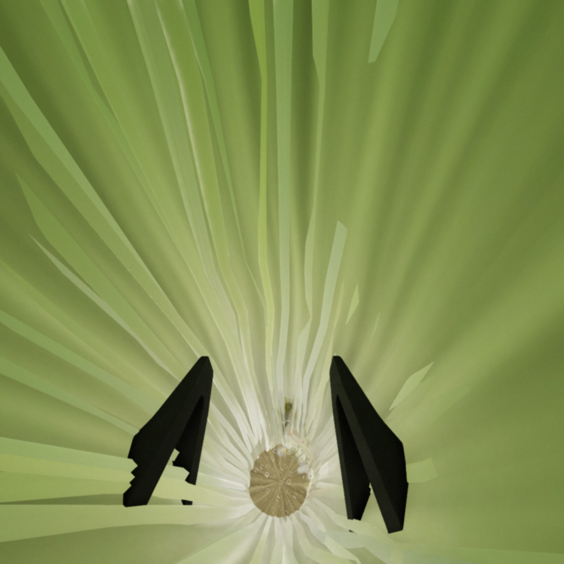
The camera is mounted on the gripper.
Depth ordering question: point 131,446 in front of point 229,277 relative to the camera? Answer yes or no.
Yes
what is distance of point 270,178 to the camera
73mm
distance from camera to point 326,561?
79mm
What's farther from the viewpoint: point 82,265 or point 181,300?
Point 181,300
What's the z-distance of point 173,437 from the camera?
76mm
